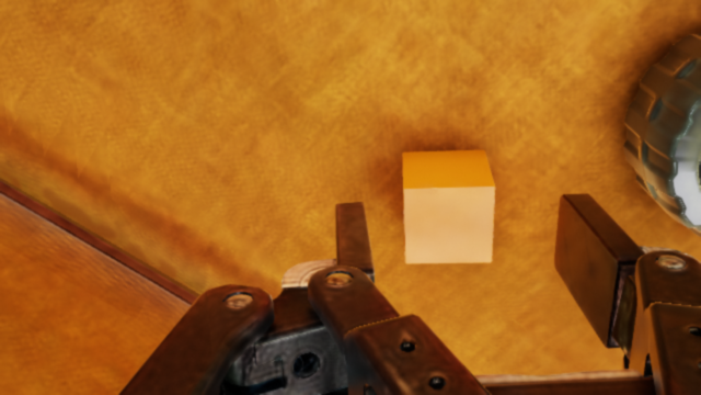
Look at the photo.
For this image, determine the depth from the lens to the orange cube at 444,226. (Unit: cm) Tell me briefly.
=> That's 18.9 centimetres.
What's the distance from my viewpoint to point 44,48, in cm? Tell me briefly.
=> Somewhere near 20.0 centimetres.
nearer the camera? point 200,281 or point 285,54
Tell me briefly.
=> Point 285,54.
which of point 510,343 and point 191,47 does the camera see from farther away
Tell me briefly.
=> Point 510,343.
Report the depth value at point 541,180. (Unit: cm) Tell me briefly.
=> Roughly 21.0 centimetres from the viewpoint.
